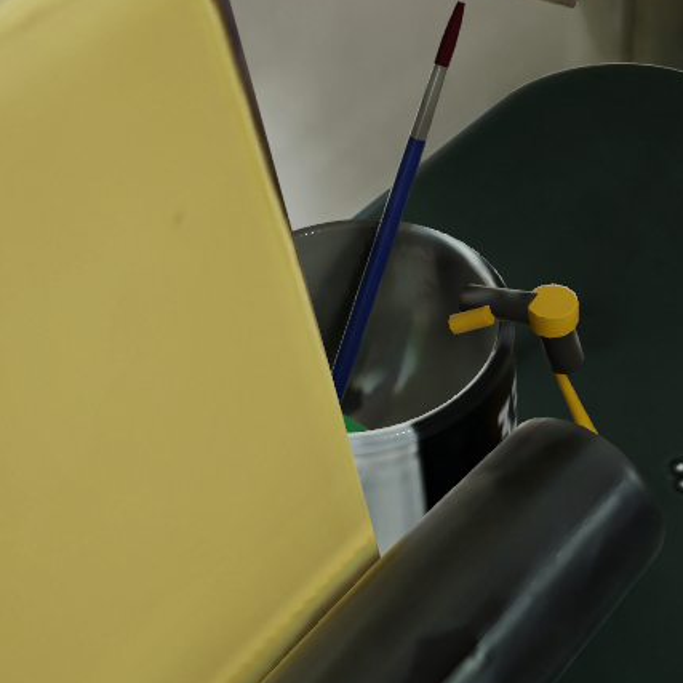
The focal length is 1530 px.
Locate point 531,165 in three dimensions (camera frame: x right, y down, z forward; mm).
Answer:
(71, -66, 571)

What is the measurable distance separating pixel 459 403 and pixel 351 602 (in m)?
0.147

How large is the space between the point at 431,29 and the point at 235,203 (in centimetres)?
44.8

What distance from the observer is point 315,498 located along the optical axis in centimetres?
22.8

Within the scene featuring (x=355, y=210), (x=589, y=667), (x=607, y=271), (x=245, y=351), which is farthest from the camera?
(x=355, y=210)

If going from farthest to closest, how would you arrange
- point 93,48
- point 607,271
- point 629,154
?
point 629,154, point 607,271, point 93,48

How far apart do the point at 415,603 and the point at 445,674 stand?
0.034 feet

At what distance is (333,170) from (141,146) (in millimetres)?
437

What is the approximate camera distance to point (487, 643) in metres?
0.204

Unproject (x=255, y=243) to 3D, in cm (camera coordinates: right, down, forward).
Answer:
(-1.2, -1.3, 20.6)

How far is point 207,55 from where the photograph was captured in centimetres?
19.1

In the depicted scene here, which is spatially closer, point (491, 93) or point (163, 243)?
point (163, 243)

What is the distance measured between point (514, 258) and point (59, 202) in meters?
0.368

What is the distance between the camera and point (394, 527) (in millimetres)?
369

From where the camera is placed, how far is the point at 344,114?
61.1 cm

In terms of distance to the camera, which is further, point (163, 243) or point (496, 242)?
point (496, 242)

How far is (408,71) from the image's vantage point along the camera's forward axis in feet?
2.074

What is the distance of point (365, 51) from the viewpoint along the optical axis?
60.4 centimetres

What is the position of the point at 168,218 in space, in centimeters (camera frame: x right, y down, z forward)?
(-2.2, -1.5, 19.2)

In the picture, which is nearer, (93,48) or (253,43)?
(93,48)

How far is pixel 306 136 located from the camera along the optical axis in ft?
1.960

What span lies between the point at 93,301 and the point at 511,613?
0.071 metres

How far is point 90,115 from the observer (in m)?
0.179
